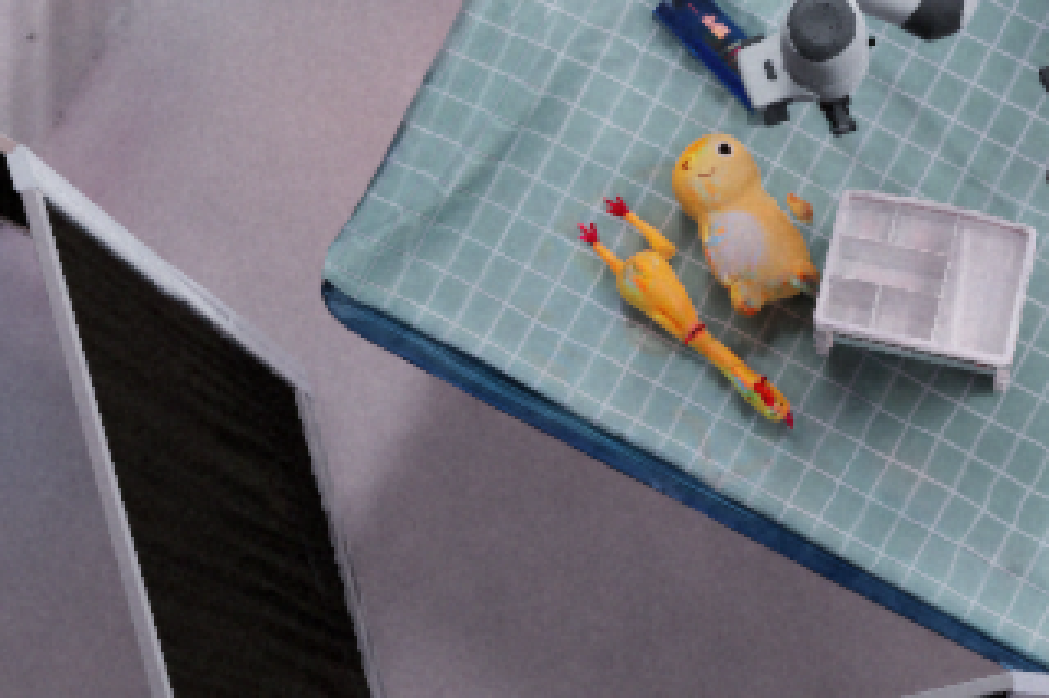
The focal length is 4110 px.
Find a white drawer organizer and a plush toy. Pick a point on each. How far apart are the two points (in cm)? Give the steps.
White drawer organizer: pixel (912, 293), depth: about 440.9 cm
Plush toy: pixel (771, 244), depth: about 455.2 cm
Offset in the image plane: about 15.8 cm
Depth offset = 455.2 - 440.9 = 14.3 cm
Straight-line distance = sqrt(offset in the image plane^2 + depth offset^2) = sqrt(15.8^2 + 14.3^2) = 21.3 cm
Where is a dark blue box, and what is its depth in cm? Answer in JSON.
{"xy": [709, 21], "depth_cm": 465.9}
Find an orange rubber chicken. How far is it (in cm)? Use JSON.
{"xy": [647, 290], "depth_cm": 459.0}
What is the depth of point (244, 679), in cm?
409.6
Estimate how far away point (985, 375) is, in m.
4.609
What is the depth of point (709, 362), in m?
4.624
